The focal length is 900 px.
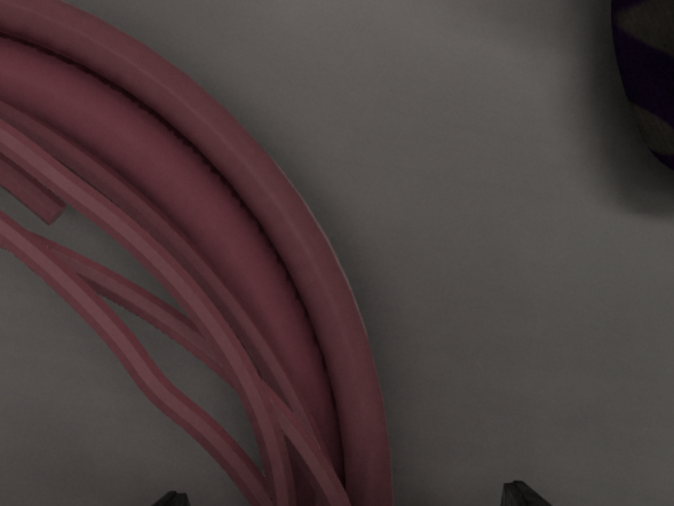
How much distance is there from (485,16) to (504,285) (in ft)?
0.173

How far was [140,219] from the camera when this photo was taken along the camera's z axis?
0.142 metres

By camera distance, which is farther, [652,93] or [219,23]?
[219,23]

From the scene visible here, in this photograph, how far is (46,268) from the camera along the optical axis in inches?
5.33

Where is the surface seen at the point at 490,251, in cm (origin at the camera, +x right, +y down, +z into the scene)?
(3.0, 0.0, 17.7)

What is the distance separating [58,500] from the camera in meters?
0.180

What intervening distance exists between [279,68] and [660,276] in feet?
0.280

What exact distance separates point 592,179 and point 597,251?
0.014 meters

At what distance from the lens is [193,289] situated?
134 millimetres

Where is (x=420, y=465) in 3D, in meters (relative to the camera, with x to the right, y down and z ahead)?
(0.017, 0.042, 0.177)

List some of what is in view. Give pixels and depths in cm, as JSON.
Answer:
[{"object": "pink headphones", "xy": [123, 132], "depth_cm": 14.1}]

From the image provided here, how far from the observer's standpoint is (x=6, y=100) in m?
0.142

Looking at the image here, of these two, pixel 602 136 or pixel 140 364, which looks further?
pixel 602 136

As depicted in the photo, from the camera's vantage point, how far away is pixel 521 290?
0.579 feet

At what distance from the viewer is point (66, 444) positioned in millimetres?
180

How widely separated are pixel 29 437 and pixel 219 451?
0.217 feet

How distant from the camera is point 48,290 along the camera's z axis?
0.180 meters
